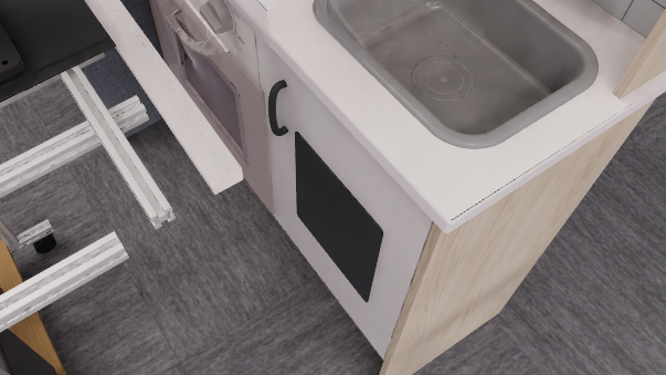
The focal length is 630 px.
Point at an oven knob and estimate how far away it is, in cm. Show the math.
Position in the image: (222, 14)
Edge pixels: (207, 1), (228, 30)
Apparent span = sqrt((228 - 207)^2 + (30 - 1)^2) = 36 px
Actual span: about 4.1 cm
Distance from the camera = focal length * actual span / apparent span = 630 * 4.1 / 36 = 71.8 cm
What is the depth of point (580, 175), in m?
0.672
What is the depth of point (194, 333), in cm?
112.8
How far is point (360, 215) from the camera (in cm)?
67.1
